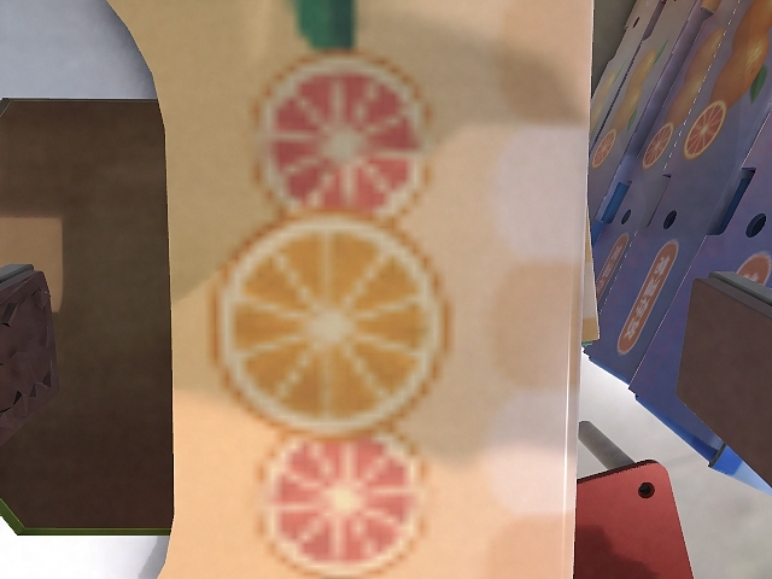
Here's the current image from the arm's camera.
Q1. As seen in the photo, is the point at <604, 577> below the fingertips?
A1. Yes.

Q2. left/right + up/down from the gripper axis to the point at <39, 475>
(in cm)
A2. Go 10.2 cm to the left and 7.5 cm down.

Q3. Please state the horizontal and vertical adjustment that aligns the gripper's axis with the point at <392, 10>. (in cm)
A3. 0.3 cm to the right and 4.7 cm up in the end effector's frame.

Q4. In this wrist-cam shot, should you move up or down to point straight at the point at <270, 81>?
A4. Head up to aim at the point at <270, 81>.

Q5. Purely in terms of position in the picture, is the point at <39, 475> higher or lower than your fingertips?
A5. The point at <39, 475> is lower in the picture.

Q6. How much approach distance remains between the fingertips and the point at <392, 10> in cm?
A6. 1.3 cm or so.

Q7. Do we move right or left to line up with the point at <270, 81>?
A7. Should be left.

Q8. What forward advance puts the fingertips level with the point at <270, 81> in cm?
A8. Still 1.0 cm.

